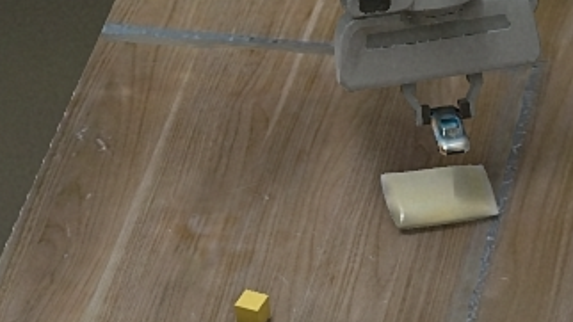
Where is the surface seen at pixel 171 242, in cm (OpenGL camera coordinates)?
(-11.3, -8.0, -372.8)

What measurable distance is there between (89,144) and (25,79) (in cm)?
156.1

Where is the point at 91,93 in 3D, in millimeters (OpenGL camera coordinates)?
(-201, 70, -3927)

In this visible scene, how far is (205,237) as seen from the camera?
3.731 meters

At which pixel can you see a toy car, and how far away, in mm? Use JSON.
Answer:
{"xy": [452, 123], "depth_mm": 3710}

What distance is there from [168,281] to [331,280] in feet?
0.523

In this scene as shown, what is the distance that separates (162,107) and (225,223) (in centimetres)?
20.4

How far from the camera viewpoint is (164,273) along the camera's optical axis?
3.693 meters

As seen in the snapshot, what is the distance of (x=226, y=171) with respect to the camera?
3.809 metres

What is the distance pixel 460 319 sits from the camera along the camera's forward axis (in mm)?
3607

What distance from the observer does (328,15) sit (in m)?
4.003

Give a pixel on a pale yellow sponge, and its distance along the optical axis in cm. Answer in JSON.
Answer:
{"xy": [433, 189], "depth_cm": 373.5}

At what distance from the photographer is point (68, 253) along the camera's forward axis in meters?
3.727

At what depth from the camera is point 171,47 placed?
3.979 meters

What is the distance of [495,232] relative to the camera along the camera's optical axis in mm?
3704

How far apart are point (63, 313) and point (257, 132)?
32.4cm
